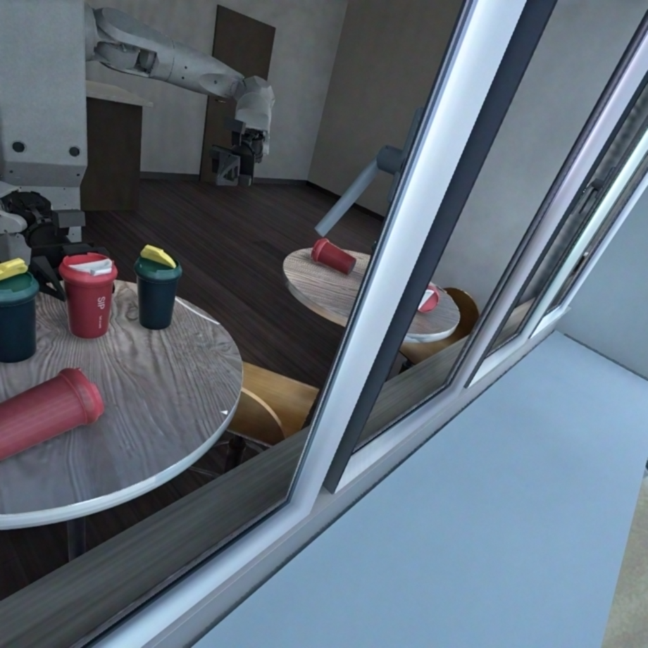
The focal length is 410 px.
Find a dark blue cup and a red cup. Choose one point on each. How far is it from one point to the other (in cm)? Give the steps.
Dark blue cup: pixel (152, 269), depth ≈ 77.1 cm
Red cup: pixel (85, 304), depth ≈ 70.2 cm
Offset across the image ≈ 10.8 cm
Depth offset = 77.1 - 70.2 = 6.9 cm
Total distance = √(offset across the image² + depth offset²) = √(10.8² + 6.9²) = 12.8 cm
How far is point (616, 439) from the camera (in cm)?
132.6
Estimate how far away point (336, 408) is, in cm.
52.9
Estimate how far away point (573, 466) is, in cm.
115.0
